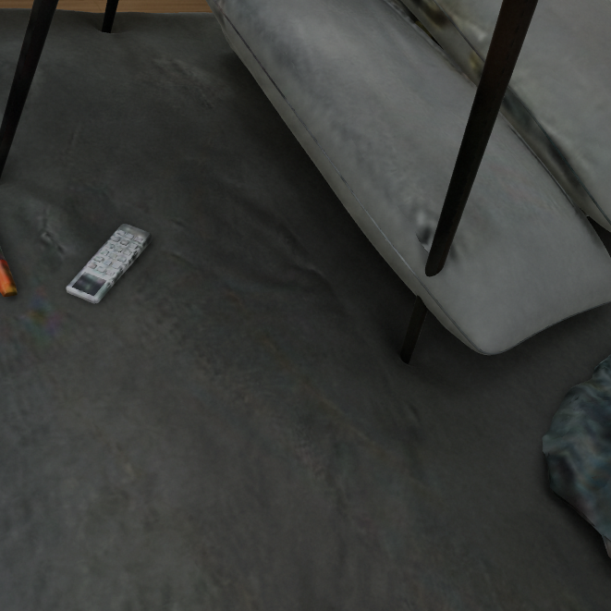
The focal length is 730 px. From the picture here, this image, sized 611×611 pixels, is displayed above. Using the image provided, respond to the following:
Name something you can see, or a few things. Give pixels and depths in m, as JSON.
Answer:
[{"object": "white remote", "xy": [92, 287], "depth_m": 0.873}]

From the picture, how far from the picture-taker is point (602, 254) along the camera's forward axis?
1.128 m

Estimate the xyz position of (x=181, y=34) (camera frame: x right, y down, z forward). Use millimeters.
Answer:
(-230, -482, 1362)

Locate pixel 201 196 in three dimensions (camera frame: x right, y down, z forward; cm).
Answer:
(-15.2, -15.2, 105.2)

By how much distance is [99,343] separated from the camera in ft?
2.714

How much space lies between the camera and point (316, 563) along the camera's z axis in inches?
29.02

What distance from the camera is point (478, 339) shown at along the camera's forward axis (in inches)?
36.22

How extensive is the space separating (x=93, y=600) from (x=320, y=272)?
548 mm

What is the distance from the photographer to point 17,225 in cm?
91.0

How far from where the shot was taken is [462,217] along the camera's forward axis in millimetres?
985

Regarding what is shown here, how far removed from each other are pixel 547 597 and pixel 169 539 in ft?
1.422

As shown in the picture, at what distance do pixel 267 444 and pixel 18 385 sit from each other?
0.285m

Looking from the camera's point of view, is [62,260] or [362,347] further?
[362,347]

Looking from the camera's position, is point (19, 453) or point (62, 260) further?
point (62, 260)

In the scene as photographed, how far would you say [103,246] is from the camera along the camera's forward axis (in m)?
0.924

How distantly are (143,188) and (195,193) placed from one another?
0.075m

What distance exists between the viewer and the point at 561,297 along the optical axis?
102.4 cm
